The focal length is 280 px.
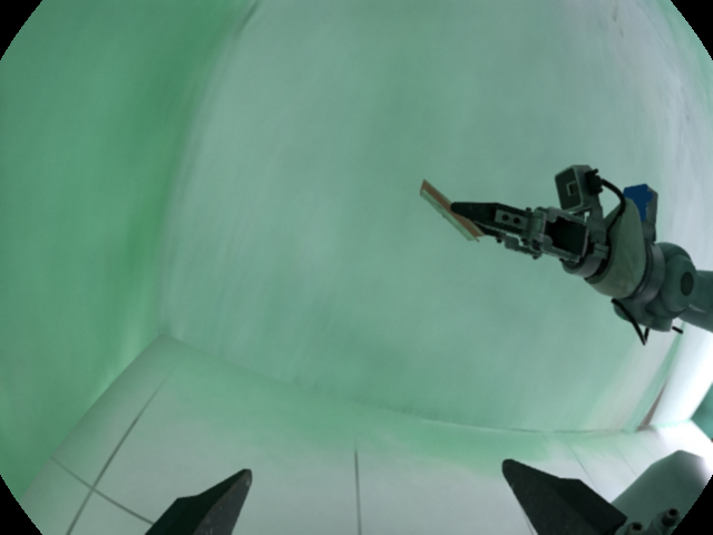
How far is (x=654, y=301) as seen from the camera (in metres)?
0.189

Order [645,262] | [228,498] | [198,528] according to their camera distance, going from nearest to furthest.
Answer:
1. [198,528]
2. [228,498]
3. [645,262]

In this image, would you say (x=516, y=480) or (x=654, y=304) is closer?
(x=516, y=480)

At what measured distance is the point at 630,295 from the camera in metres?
0.198

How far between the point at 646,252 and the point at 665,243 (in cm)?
7.0

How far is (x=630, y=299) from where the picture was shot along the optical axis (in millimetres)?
202

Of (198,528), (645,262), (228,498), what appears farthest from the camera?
(645,262)

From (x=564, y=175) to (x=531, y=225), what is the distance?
0.314 feet

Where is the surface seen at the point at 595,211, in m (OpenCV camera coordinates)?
(0.225, -0.053, 0.198)

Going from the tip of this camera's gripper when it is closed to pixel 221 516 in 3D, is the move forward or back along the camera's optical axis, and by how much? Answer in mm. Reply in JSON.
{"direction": "back", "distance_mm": 42}

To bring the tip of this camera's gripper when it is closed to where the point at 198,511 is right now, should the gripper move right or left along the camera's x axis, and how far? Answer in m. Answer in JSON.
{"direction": "left", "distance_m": 0.053}

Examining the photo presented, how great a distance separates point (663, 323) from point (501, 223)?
0.838 feet

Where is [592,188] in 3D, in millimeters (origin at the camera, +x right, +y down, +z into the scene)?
(216, -72, 191)

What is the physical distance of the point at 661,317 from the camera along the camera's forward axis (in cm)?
18.4

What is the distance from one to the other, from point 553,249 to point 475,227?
68 millimetres

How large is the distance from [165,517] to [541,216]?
0.854 feet

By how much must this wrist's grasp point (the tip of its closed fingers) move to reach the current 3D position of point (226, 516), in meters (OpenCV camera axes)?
(-0.050, -0.003, -0.039)

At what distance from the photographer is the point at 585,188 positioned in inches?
7.81

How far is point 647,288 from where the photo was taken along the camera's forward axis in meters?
0.179

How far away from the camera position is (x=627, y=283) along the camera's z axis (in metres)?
0.185

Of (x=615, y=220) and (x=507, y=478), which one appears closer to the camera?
(x=507, y=478)

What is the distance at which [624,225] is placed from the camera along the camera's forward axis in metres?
0.181

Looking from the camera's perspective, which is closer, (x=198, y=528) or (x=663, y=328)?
(x=198, y=528)

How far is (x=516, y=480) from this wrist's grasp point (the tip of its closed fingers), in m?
0.056

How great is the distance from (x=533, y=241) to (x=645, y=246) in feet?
0.525

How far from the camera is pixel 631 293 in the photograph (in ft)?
0.645

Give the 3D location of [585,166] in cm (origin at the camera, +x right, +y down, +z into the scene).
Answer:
(21.9, -9.7, 19.8)
